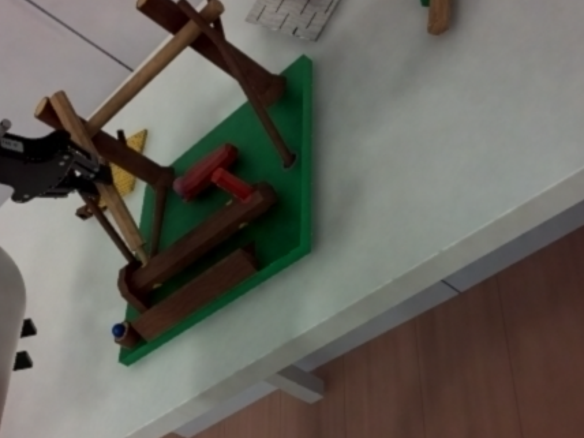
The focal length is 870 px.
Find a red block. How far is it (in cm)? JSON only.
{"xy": [232, 182], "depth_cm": 71.1}
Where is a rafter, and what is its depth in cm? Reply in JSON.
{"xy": [122, 210], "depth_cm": 82.1}
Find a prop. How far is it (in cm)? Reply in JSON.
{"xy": [253, 96], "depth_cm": 73.4}
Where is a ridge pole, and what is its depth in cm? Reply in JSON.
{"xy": [96, 119], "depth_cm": 82.7}
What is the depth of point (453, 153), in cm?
60.4
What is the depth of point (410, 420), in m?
1.56
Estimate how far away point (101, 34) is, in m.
1.16
